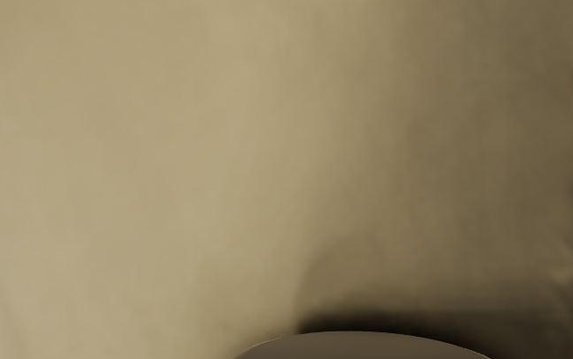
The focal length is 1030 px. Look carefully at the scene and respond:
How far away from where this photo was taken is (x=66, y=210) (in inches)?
4.07

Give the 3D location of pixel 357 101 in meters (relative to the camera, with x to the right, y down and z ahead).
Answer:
(0.007, -0.008, 0.101)

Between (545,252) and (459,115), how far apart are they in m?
0.016

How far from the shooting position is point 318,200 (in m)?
0.102

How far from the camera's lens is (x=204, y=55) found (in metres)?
0.101

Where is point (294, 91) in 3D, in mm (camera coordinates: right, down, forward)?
(1, -9, 101)

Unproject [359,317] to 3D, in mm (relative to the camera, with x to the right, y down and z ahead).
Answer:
(7, 14, 103)

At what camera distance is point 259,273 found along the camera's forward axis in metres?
0.103

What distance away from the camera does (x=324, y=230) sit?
10.2cm

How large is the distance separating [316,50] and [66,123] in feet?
0.084

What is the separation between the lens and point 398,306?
103 millimetres

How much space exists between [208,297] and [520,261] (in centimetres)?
3.1

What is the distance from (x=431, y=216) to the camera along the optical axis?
0.102 meters

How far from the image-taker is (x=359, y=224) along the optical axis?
10.2 cm

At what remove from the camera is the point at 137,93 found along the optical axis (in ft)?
0.333
